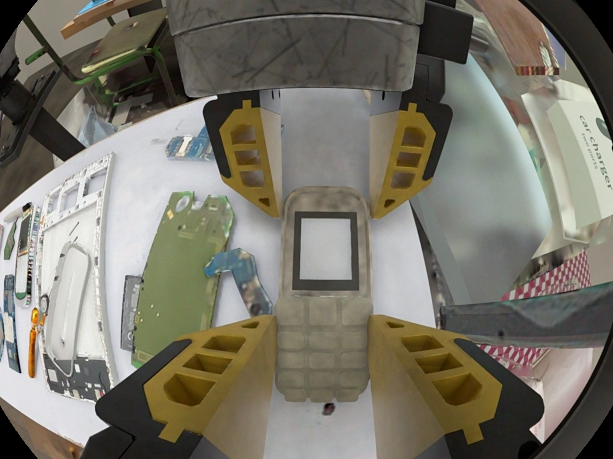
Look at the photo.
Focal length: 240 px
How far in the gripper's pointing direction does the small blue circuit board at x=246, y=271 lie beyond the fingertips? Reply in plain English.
Looking down the gripper's axis, the fingertips are behind the small blue circuit board at x=246, y=271 by 3.9 cm.

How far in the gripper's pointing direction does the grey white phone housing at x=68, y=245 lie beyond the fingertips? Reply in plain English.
Looking down the gripper's axis, the fingertips are behind the grey white phone housing at x=68, y=245 by 4.4 cm.

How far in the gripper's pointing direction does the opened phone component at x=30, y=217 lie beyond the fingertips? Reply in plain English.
Looking down the gripper's axis, the fingertips are behind the opened phone component at x=30, y=217 by 6.0 cm.

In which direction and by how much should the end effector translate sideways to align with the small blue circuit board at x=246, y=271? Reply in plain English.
The lateral offset of the small blue circuit board at x=246, y=271 from the gripper fingertips is 4.1 cm left.

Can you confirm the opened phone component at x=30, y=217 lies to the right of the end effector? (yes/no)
No

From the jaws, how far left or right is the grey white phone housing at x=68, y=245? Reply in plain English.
The left-right offset of the grey white phone housing at x=68, y=245 with respect to the end effector is 21.6 cm left.

